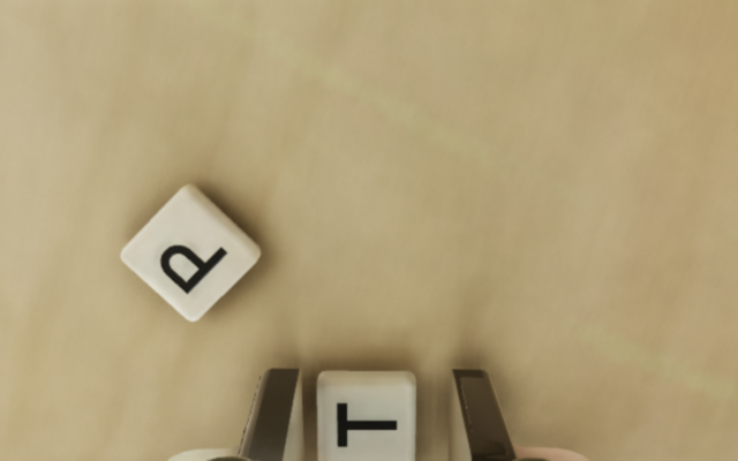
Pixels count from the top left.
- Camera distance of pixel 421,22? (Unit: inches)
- Roughly 5.6 in.
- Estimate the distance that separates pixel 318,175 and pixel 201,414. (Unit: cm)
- Best guess: 5.3 cm.
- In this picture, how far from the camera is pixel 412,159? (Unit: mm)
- Close to 147 mm.
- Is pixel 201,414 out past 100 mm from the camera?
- Yes.
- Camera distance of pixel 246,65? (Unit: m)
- Roughly 0.143 m from the viewpoint.
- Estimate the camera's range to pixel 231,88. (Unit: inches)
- The camera is 5.7 in from pixel 231,88.
